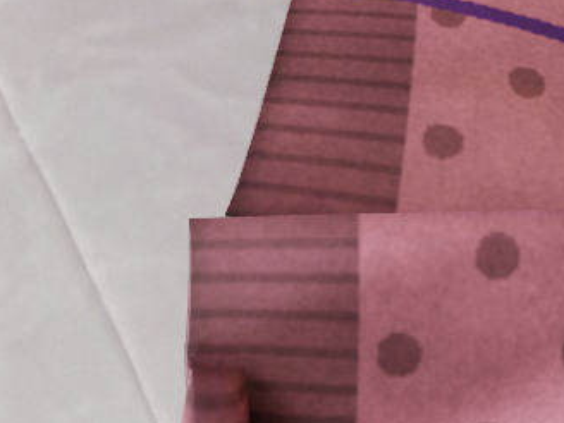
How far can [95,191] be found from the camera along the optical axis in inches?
9.96

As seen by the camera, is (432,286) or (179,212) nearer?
(432,286)

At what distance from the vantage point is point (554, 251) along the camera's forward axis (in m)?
0.09

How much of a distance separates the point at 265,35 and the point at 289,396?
213 mm

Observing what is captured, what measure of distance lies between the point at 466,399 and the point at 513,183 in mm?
42

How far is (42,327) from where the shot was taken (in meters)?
0.25

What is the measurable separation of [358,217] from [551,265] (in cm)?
3.7

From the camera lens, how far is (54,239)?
250mm

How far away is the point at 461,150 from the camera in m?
0.10

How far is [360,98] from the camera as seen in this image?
11.1 centimetres

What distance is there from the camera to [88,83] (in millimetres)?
245

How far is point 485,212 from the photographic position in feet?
0.31

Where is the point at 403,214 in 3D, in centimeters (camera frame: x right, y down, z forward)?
(2.2, 0.0, 9.6)

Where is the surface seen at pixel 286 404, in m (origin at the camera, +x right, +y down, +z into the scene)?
(0.001, 0.036, 0.097)

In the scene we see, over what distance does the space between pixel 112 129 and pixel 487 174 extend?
7.82 inches

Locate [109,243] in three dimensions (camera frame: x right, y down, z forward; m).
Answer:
(-0.086, 0.016, 0.257)

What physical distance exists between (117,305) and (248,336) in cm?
18.2

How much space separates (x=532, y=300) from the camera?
3.56 inches

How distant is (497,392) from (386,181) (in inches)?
1.80

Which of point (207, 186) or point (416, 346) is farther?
point (207, 186)
